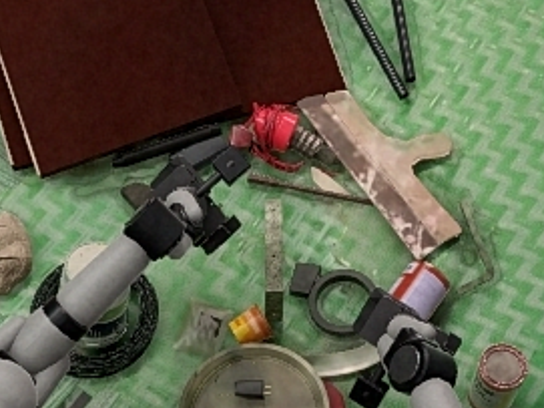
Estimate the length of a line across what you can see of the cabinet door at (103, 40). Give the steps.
True span ~ 34.4 cm
Edge pixels: (4, 74), (204, 7)
Apparent span = sqrt((204 - 4)**2 + (74 - 7)**2) = 211 px
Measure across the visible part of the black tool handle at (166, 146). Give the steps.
True span ~ 18.3 cm
Edge pixels: (112, 165), (220, 128)
Apparent span = sqrt((220 - 112)**2 + (165 - 128)**2) = 114 px
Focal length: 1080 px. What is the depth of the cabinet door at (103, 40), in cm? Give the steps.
Distance from the camera = focal length * true span / apparent span = 1080 * 34.4 / 211 = 176.1 cm
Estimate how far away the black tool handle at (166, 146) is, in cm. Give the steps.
Distance from the camera = focal length * true span / apparent span = 1080 * 18.3 / 114 = 173.4 cm
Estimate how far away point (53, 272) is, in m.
1.648
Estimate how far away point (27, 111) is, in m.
1.696
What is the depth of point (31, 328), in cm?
135.8
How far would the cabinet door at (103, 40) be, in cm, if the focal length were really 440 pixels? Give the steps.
Distance from the camera = focal length * true span / apparent span = 440 * 34.4 / 211 = 71.7 cm
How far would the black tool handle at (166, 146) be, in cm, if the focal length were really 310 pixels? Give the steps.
Distance from the camera = focal length * true span / apparent span = 310 * 18.3 / 114 = 49.8 cm
